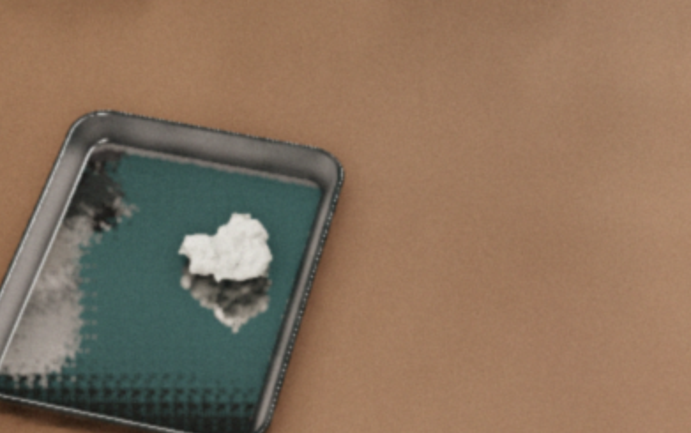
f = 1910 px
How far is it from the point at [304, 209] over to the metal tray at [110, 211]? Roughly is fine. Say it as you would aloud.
Fourteen centimetres
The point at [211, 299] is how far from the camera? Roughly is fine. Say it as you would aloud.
One hundred twenty-nine centimetres
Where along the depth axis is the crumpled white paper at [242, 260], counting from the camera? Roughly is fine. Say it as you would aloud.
One hundred twenty-seven centimetres
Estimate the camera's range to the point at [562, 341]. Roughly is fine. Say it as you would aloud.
One hundred twenty-eight centimetres
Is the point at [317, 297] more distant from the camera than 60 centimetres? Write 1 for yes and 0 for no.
1
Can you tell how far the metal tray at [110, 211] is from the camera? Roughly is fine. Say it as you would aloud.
One hundred thirty-four centimetres
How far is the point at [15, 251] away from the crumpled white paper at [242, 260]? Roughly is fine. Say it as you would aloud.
Sixteen centimetres
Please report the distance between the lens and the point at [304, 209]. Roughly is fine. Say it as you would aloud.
One hundred thirty-five centimetres
